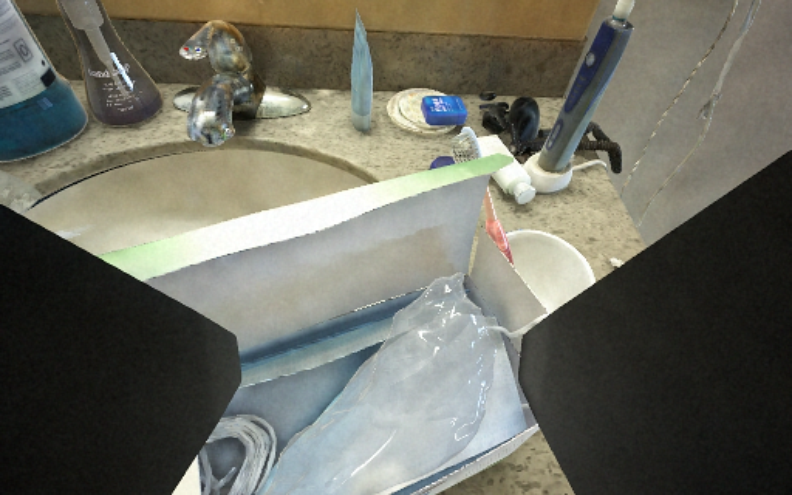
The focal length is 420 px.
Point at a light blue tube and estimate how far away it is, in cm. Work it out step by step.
Location: (361, 64)
Edges: (361, 24), (361, 116)
Span in pixels = 116 - 24 = 92 px
True span ≈ 9.6 cm
Depth = focal length · true span / span in pixels = 420 · 9.6 / 92 = 43.8 cm
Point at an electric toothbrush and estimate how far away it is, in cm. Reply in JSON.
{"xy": [554, 147], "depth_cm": 42.9}
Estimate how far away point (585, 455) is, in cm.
6.2
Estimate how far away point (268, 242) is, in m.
0.150
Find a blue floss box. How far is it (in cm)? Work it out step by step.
Location: (449, 113)
Edges: (420, 110), (466, 110)
Span in pixels = 466 - 420 = 46 px
True span ≈ 5.6 cm
Depth = focal length · true span / span in pixels = 420 · 5.6 / 46 = 51.1 cm
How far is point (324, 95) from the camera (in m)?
0.548
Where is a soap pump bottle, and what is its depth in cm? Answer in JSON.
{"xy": [112, 101], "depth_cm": 45.5}
